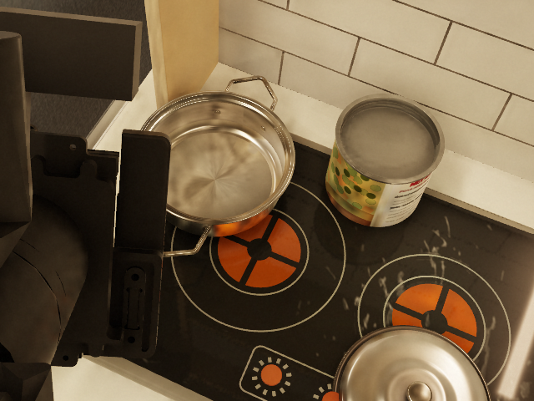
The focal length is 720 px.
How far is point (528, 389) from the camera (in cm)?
41.5
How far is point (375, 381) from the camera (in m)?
0.403
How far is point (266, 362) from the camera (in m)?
0.413
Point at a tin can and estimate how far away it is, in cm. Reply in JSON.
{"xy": [375, 178], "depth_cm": 41.6}
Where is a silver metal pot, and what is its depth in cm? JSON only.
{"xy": [222, 131], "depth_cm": 49.2}
